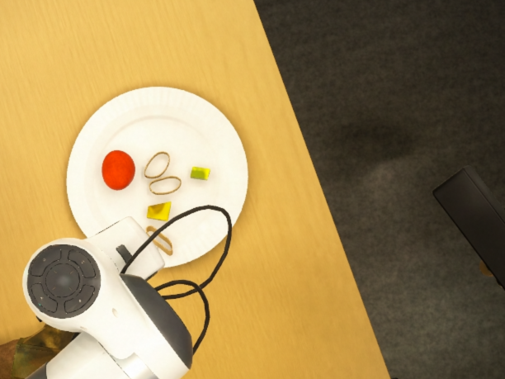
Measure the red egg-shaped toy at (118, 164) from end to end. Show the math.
Physical size ≈ 5.1 cm
Edge pixels: (118, 150), (118, 190)
Apparent size = 190 − 150 = 40 px
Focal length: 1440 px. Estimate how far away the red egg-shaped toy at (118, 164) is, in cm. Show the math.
Distance = focal length × physical size / apparent size = 1440 × 5.1 / 40 = 183.6 cm
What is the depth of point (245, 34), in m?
1.83
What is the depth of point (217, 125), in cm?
180.1
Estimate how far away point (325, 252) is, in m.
1.78
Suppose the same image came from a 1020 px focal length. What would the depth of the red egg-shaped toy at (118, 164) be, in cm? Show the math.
Distance = focal length × physical size / apparent size = 1020 × 5.1 / 40 = 130.1 cm
